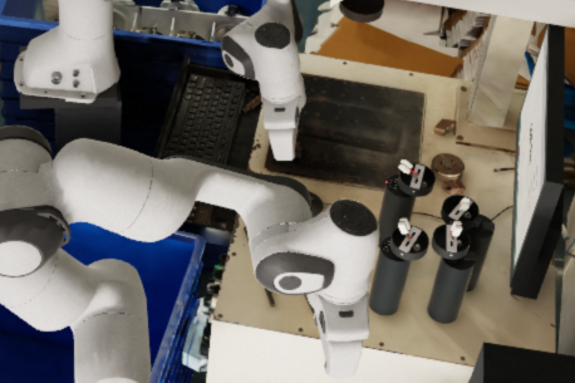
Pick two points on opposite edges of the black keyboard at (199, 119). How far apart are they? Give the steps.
Physical size ≈ 12.6 cm
Opposite edges: (178, 114), (233, 129)
Apparent size = √((233 − 178)² + (129 − 114)²) = 57 px
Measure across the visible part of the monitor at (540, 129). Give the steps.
Physical size ≈ 51.1 cm
Opposite edges: (534, 298), (545, 30)
Apparent size = √((545 − 534)² + (298 − 30)²) = 268 px
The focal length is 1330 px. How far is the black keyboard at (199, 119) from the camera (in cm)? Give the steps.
Depth = focal length × physical size / apparent size = 1330 × 12.6 / 57 = 294.0 cm
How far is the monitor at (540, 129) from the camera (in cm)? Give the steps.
Depth = focal length × physical size / apparent size = 1330 × 51.1 / 268 = 253.6 cm
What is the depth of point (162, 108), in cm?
317.0
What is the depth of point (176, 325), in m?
2.444
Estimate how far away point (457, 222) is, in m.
2.348
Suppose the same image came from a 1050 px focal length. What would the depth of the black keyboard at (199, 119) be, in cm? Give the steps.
Depth = focal length × physical size / apparent size = 1050 × 12.6 / 57 = 232.1 cm
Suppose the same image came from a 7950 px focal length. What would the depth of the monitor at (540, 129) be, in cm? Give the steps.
Depth = focal length × physical size / apparent size = 7950 × 51.1 / 268 = 1515.8 cm
